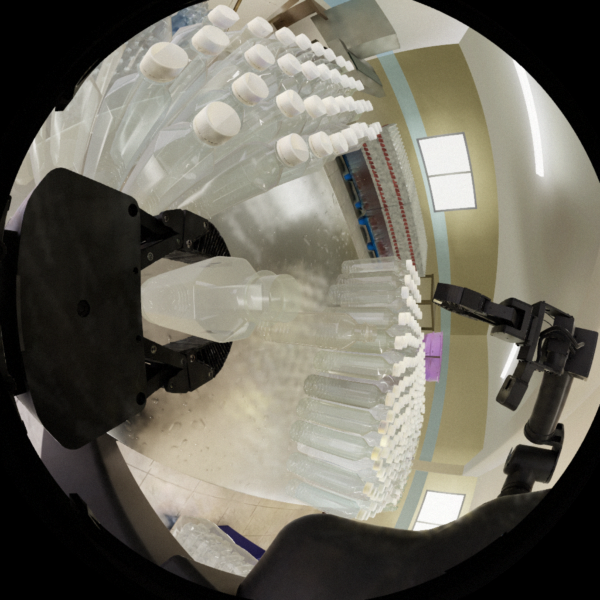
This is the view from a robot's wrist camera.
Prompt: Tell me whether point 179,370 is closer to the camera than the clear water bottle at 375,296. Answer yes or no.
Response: yes

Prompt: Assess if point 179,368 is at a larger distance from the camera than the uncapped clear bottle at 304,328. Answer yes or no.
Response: no

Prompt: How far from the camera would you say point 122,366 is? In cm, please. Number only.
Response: 6.1

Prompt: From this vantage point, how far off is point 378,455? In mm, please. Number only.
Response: 380

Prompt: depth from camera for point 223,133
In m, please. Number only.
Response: 0.112

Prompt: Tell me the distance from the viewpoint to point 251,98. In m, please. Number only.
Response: 0.135

